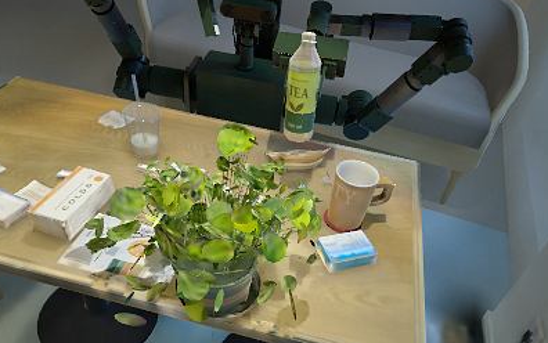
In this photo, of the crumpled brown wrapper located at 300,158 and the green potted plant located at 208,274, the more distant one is the crumpled brown wrapper.
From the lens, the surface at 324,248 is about 2.8 feet away.
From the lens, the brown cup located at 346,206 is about 2.9 feet away.
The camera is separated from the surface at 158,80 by 4.6 feet.
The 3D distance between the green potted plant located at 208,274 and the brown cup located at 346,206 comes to 1.2 feet.
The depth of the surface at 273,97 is 4.4 feet.
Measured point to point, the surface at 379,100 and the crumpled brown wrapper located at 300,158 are 1.1 feet apart.
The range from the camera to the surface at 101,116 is 3.9 feet.
